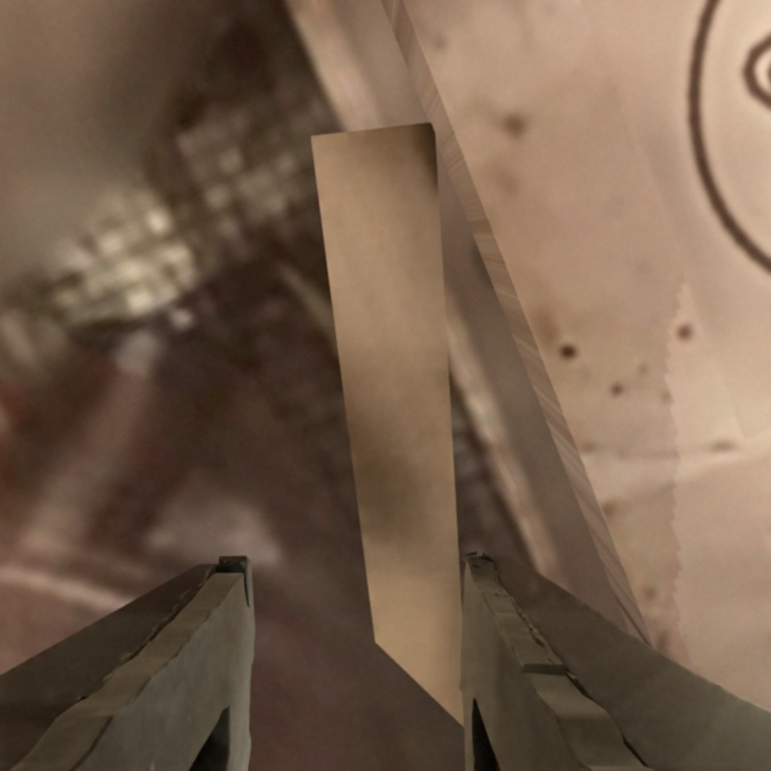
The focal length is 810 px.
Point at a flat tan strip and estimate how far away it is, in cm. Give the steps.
Location: (412, 527)
Endpoints: (372, 128), (439, 704)
Size in the image = sqrt((439 - 372)^2 + (704 - 128)^2) = 580 px
Physical size: about 6.1 cm
Distance = focal length * physical size / size in the image = 810 * 6.1 / 580 = 8.5 cm
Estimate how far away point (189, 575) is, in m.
0.072
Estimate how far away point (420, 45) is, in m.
0.065
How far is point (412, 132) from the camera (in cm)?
7.8
